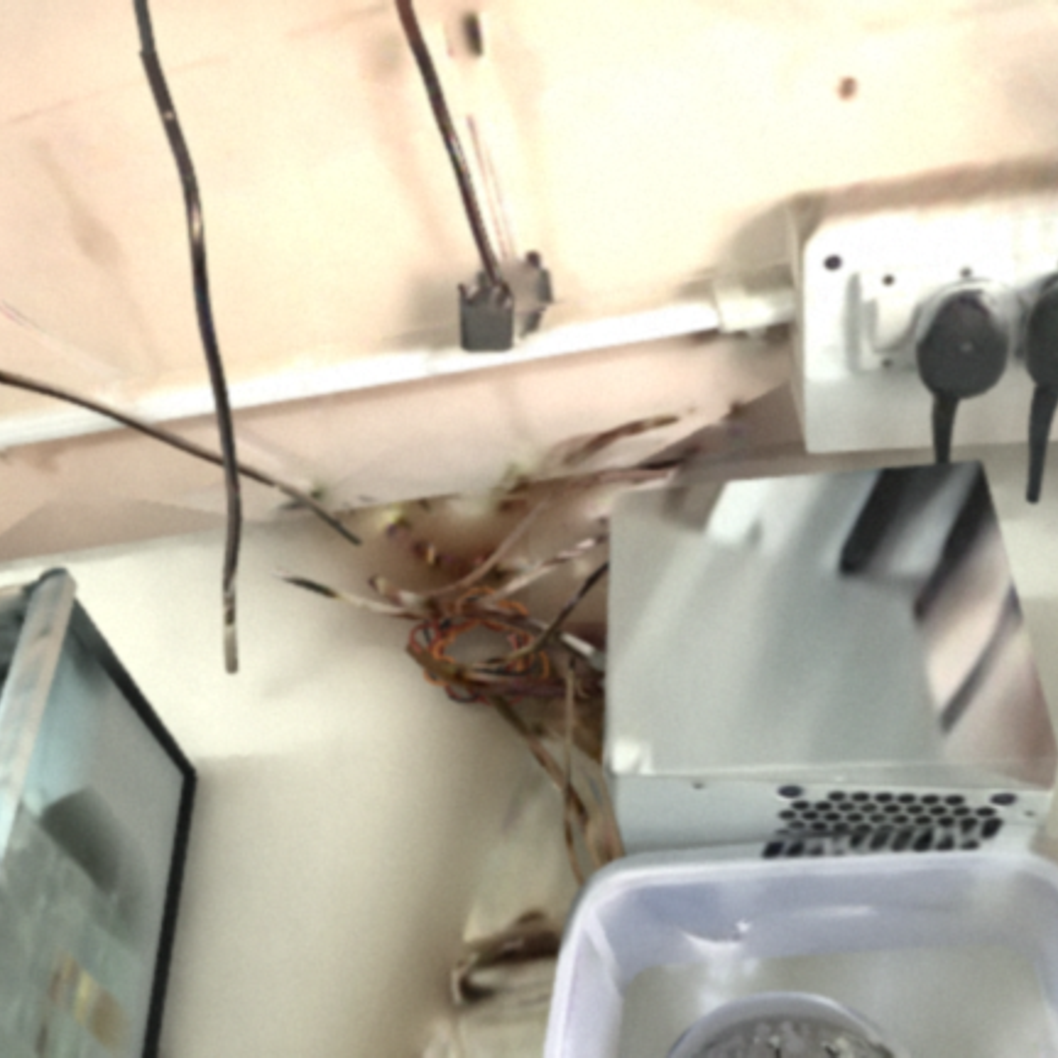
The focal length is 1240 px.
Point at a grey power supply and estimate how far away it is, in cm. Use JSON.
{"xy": [794, 601], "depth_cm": 47.3}
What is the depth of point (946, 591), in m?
0.460
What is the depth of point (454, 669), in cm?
59.2
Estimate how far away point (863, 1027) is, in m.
0.424
